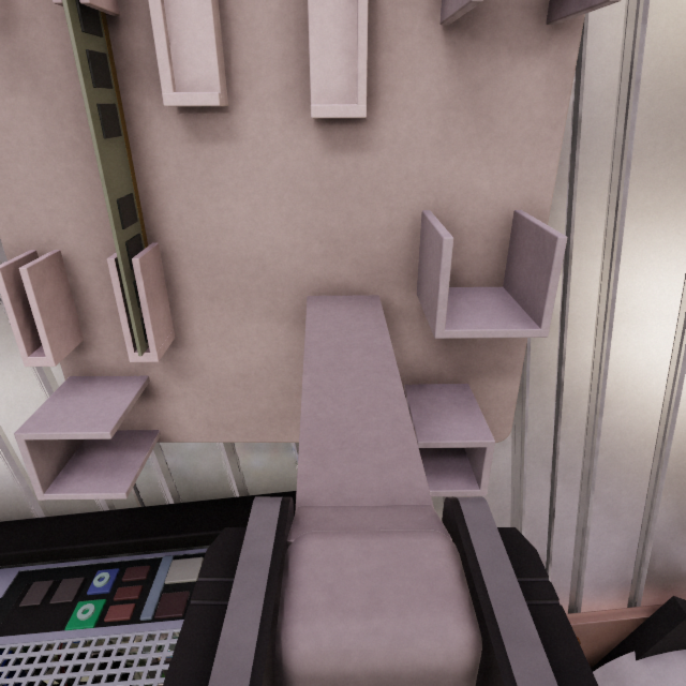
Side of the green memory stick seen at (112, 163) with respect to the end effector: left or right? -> left
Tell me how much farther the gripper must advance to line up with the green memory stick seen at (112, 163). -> around 10.5 centimeters
